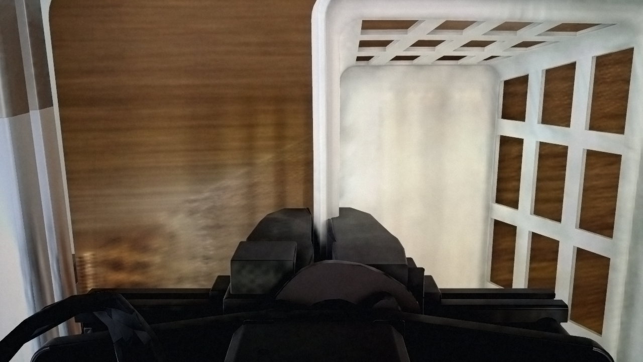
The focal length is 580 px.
Relative to the camera, is the point at (381,5) farther off than the point at (466,175)? Write 1 for yes and 0 for no.
Answer:
0
How long would a straight line from the point at (255,223) to the point at (149,259) be?
Answer:
In the real scene, the point at (255,223) and the point at (149,259) are separated by 42mm, point to point.
Find the distance between the point at (237,48) and the camera.
Answer:
The point at (237,48) is at a depth of 208mm.
What depth would a depth sensor at the camera report for the point at (149,259)?
Answer:
Relative to the camera, the point at (149,259) sits at a depth of 220mm.
From the viewpoint of this shot, is the point at (255,223) under 100mm away? Write 1 for yes and 0 for no.
Answer:
0
Depth estimate for the point at (96,1), please.
Answer:
The picture puts the point at (96,1) at a depth of 200mm.
Quick one: depth of the point at (70,179)?
Answer:
The distance from the camera to the point at (70,179) comes out to 211mm.
